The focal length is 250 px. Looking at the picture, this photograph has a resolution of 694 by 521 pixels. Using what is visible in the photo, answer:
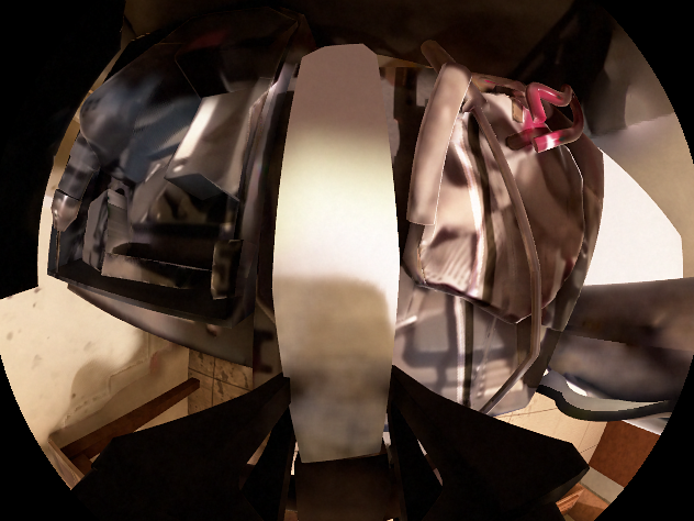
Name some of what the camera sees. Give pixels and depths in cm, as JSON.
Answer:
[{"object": "bent pink handles", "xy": [530, 89], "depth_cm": 8.8}, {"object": "thin bent rod", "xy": [478, 102], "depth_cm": 10.5}]

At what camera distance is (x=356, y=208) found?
80 millimetres

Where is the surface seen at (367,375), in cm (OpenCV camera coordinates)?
(0.6, 3.6, 7.3)

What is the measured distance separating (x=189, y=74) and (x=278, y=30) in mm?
96

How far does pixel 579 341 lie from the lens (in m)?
0.136

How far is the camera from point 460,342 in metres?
0.154

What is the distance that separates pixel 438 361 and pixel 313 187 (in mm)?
139

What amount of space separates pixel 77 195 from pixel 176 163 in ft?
0.446

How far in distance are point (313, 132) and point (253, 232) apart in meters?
0.093

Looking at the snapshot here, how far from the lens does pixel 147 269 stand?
14.7 cm

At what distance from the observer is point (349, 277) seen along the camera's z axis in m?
0.077

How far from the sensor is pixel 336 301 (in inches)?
3.01

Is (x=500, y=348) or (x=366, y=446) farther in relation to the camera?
(x=500, y=348)

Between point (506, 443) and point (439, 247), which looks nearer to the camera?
point (506, 443)

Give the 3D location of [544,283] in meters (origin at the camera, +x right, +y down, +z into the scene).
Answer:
(0.128, 0.015, 0.125)

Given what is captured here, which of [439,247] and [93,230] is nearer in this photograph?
[439,247]

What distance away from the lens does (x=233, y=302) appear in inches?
5.39

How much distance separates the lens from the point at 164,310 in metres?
0.135
